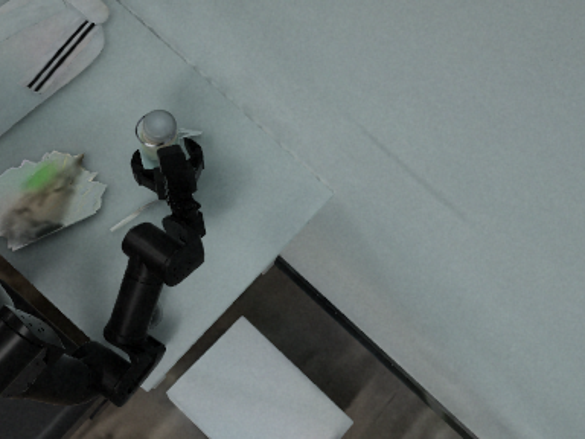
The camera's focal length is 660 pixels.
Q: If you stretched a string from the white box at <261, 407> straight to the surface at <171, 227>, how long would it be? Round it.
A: ~0.8 meters
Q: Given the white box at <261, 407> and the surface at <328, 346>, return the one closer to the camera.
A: the white box at <261, 407>
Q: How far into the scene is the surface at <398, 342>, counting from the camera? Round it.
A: ~2.0 meters
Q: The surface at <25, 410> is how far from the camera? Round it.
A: ~1.8 meters
